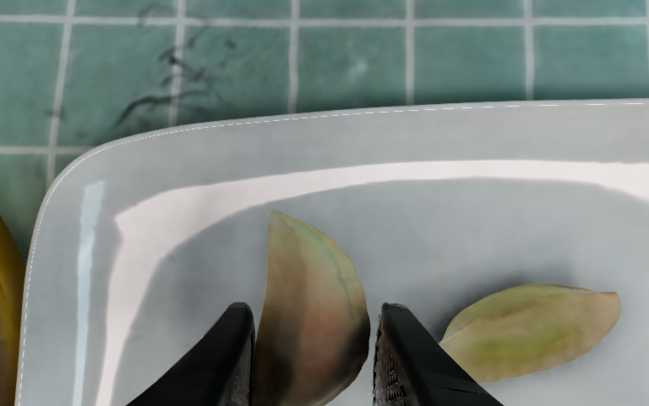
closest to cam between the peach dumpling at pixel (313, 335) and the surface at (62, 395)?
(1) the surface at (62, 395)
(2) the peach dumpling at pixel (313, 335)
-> 2
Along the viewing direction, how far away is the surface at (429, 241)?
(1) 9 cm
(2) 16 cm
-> 2
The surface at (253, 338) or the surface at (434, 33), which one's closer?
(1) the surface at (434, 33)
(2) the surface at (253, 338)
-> 2
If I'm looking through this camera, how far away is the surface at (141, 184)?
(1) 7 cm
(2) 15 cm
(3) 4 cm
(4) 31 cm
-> 2
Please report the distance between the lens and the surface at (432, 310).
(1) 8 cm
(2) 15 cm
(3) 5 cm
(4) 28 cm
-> 2
